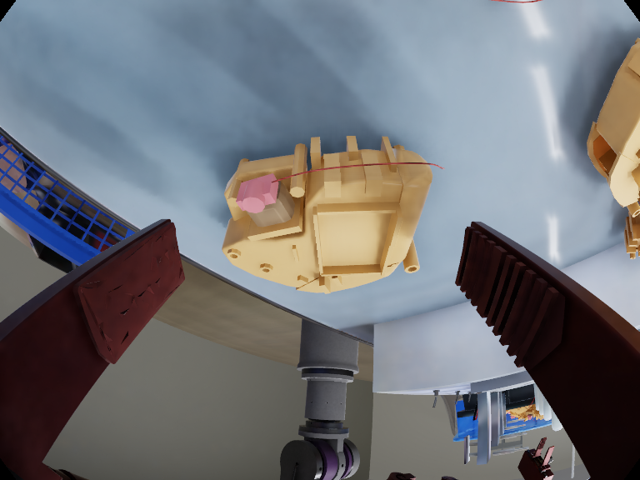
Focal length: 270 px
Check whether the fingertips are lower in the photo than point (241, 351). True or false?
False.

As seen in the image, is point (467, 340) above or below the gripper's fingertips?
Below.

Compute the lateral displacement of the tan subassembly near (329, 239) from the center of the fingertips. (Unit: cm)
right: 0.3

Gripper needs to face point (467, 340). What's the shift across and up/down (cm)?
right: 11.7, then down: 10.7

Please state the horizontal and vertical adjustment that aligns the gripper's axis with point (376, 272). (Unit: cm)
right: 2.4, then down: 2.1

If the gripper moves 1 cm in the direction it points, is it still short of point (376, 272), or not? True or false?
True.

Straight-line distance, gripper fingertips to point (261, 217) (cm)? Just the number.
2.5

